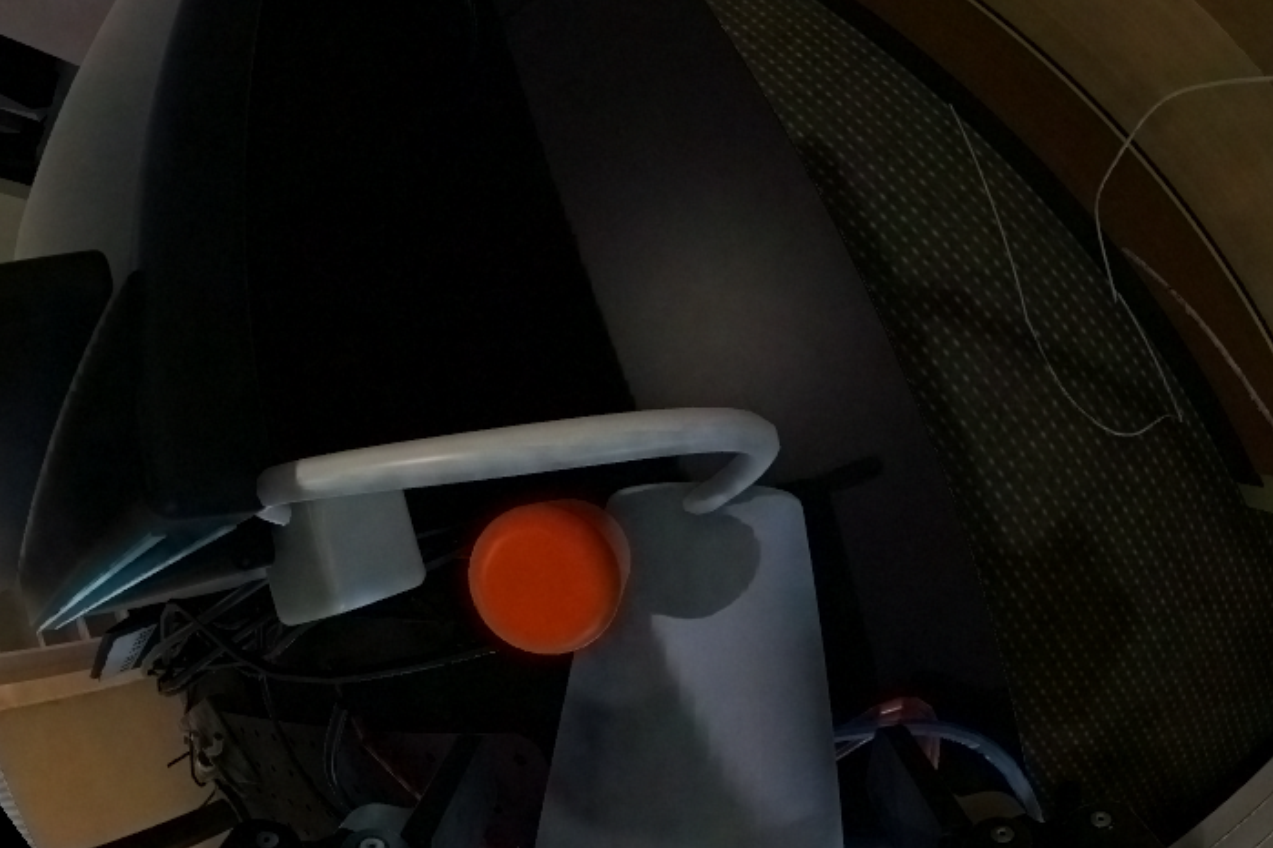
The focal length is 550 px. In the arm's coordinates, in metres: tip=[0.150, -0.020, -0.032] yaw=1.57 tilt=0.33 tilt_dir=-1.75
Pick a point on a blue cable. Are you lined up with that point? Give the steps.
Blue cable: at (944, 726)
Spot straight below the gripper: (689, 733)
Offset right in the image ≈ 0.070 m
Offset up in the image ≈ -0.015 m
Image right, in the arm's axes = (cos(yaw), sin(yaw)) = (cos(1.57), sin(1.57)) = (0.001, 1.000)
Image up, in the arm's axes = (-sin(yaw), cos(yaw)) = (-1.000, 0.001)
Move = offset right · image right + offset up · image up = 0.070 · (0.001, 1.000) + (-0.015) · (-1.000, 0.001) = (0.015, 0.070) m
New position = tip + move = (0.150, -0.020) + (0.015, 0.070) = (0.165, 0.050) m
Length of the move = √(0.015² + 0.070²) = 0.072 m
Lined up (within 0.02 m)? 0.072 ≥ 0.02, so no
